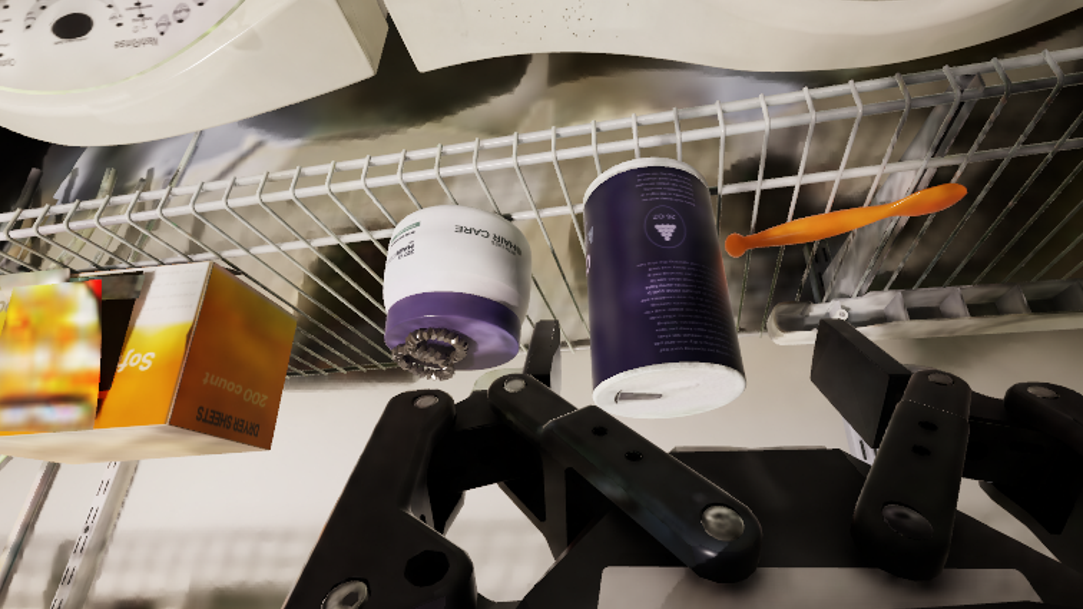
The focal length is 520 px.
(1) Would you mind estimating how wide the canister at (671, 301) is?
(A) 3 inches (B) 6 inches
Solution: A
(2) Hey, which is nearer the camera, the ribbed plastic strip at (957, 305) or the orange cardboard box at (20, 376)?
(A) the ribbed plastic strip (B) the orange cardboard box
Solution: B
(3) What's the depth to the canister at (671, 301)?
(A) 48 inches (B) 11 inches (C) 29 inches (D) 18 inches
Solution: B
